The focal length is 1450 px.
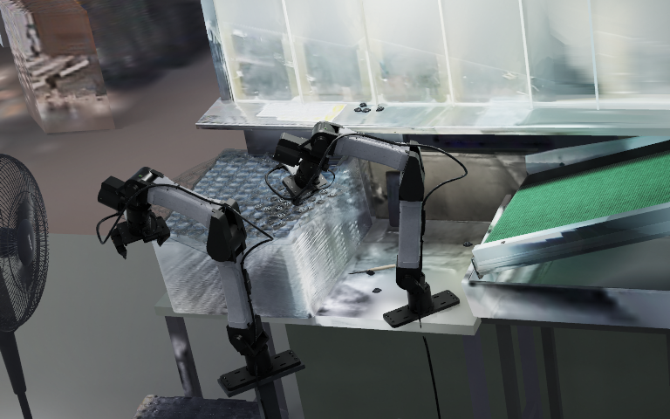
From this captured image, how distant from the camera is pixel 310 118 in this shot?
4.089m

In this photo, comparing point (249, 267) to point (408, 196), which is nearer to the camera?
point (408, 196)

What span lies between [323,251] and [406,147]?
19.23 inches

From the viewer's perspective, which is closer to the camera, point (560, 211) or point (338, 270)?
point (560, 211)

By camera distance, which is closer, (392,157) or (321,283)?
(392,157)

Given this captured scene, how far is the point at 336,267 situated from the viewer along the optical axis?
4.018m

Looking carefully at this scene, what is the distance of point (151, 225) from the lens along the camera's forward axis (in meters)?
3.636

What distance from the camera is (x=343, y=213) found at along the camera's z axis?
4072 mm

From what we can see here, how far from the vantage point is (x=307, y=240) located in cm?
384.5

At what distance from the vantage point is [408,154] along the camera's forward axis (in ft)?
11.687

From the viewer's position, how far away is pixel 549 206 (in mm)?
3743

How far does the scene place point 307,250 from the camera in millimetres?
3843

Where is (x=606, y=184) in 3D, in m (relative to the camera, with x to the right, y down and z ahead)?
(0.694, -0.064, 3.707)

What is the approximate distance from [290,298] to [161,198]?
0.539 m

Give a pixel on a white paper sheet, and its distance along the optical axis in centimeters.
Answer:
[294, 110], 415.4 centimeters

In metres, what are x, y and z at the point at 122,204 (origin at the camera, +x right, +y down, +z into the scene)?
(-0.521, -0.012, 3.561)

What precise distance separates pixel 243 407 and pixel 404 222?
787 mm

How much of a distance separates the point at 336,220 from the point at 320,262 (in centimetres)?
16.0
